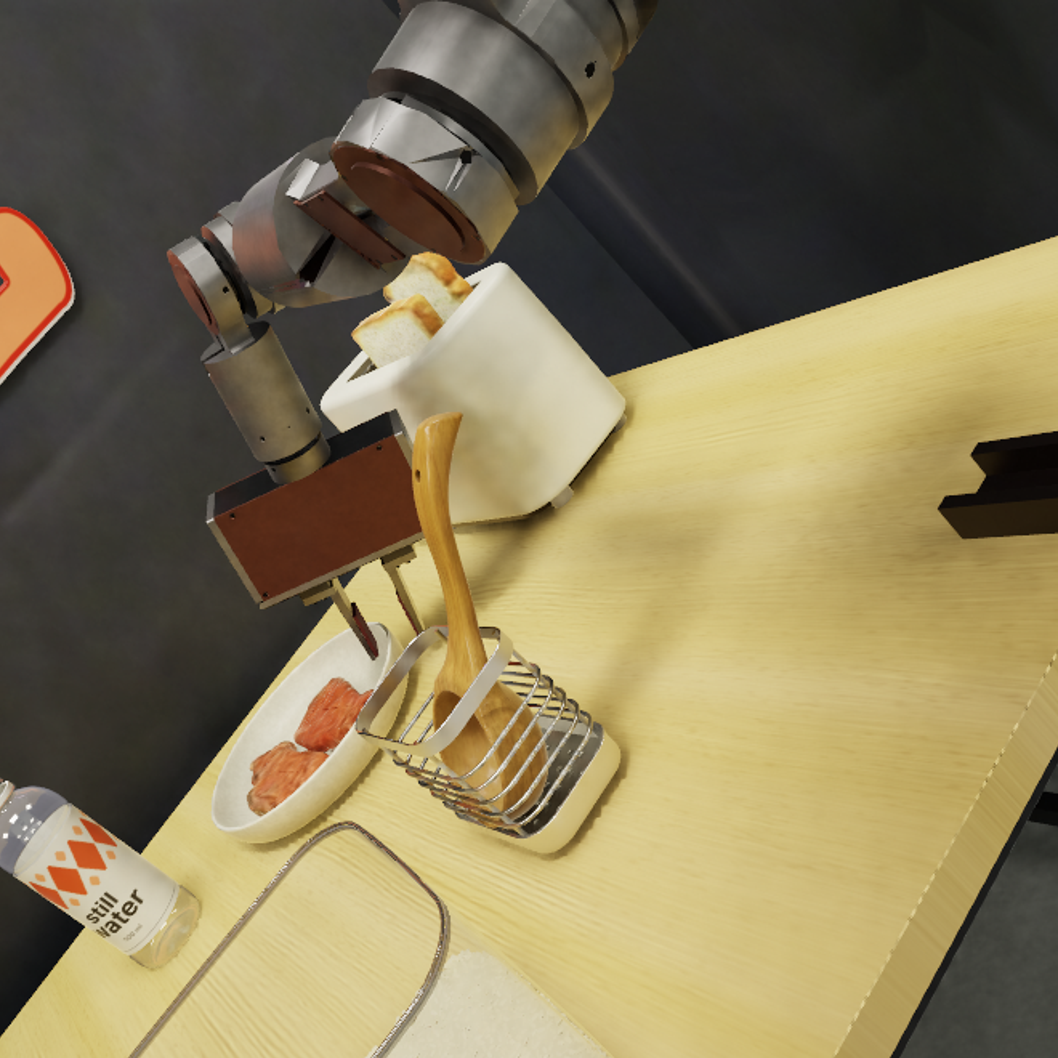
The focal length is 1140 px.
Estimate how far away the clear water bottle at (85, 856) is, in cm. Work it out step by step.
Actual span ~ 6.6 cm
Opposite edges: (53, 903), (105, 829)
Span in pixels = sqrt((105 - 53)**2 + (903 - 829)**2) = 90 px
Depth = focal length * actual span / span in pixels = 1140 * 6.6 / 90 = 83.6 cm
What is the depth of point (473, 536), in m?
1.004
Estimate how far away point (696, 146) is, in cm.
123.6
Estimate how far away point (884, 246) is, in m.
1.207
